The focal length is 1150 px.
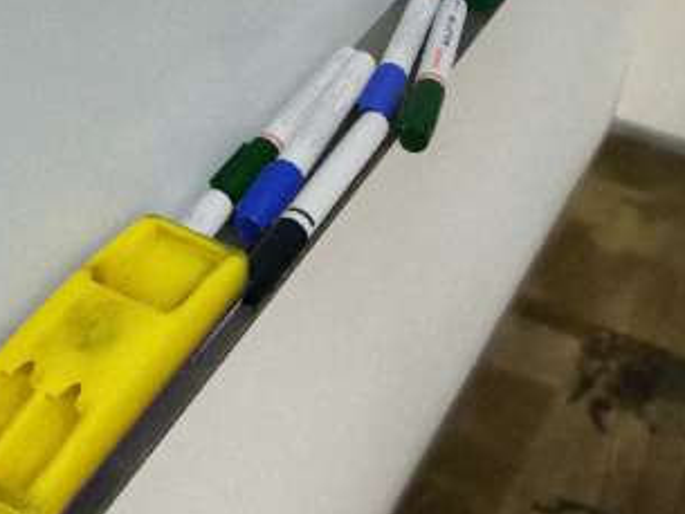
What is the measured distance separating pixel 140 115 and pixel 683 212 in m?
1.516

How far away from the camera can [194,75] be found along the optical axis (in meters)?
0.486

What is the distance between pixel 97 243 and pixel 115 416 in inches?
3.33

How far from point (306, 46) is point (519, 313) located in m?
1.115

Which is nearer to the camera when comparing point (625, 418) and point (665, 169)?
point (625, 418)

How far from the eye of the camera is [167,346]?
0.427 meters

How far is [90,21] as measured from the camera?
399 mm

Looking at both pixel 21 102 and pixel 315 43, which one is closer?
pixel 21 102

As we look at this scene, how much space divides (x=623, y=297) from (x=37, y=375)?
4.552 ft

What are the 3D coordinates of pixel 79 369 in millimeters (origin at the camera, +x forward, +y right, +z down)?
(407, -94, 40)

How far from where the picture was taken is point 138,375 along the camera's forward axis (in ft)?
1.352

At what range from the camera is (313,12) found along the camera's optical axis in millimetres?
582

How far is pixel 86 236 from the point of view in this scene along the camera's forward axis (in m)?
0.450

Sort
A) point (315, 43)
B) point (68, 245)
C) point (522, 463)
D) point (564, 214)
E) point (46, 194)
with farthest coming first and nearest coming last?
1. point (564, 214)
2. point (522, 463)
3. point (315, 43)
4. point (68, 245)
5. point (46, 194)

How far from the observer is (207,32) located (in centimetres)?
48.3

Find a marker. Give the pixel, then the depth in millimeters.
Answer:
(445, 43), 626 millimeters

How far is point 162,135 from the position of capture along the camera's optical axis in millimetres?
479

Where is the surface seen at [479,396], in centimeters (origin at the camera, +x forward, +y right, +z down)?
(153.8, 18.1, 18.4)
